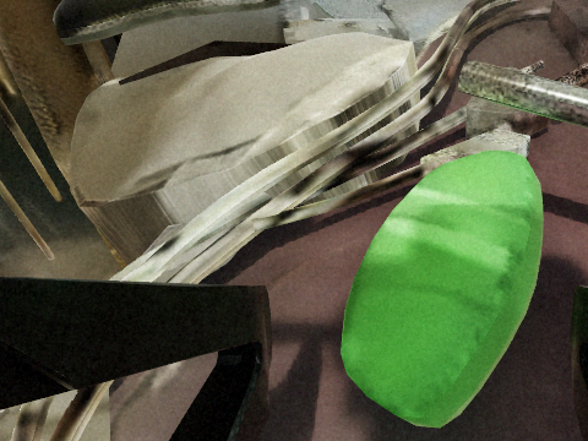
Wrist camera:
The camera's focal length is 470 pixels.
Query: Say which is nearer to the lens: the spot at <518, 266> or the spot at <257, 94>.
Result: spot at <518, 266>
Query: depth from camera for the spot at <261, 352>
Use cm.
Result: 8.1
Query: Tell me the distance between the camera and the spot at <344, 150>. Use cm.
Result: 15.3
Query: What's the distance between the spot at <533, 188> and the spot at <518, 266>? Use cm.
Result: 2.8
